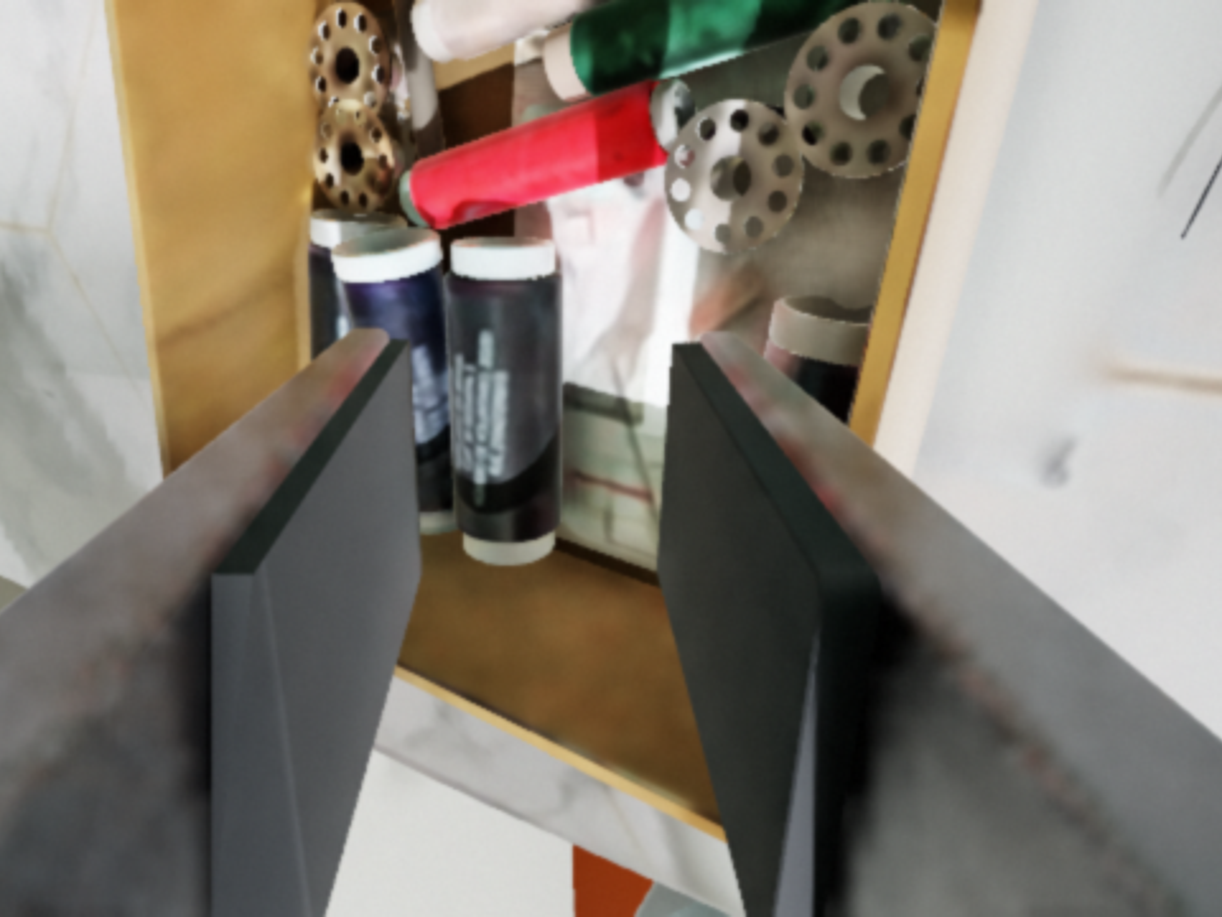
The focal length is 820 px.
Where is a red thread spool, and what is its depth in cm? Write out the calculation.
Position in the image: (584, 133)
Opposite edges: (536, 120), (560, 193)
Size in pixels = sqrt((560 - 536)**2 + (193 - 120)**2) = 77 px
Actual size ~ 1.2 cm
Distance from the camera = focal length * actual size / size in pixels = 820 * 1.2 / 77 = 12.8 cm
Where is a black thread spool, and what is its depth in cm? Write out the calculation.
Position in the image: (500, 360)
Opposite edges: (502, 237), (502, 564)
Size in pixels = 564 - 237 = 327 px
Actual size ~ 5.9 cm
Distance from the camera = focal length * actual size / size in pixels = 820 * 5.9 / 327 = 14.8 cm
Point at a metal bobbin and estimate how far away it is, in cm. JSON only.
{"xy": [861, 54], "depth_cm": 10.4}
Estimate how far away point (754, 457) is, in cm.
5.6
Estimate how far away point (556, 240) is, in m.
0.146
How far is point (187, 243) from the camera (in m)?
0.142
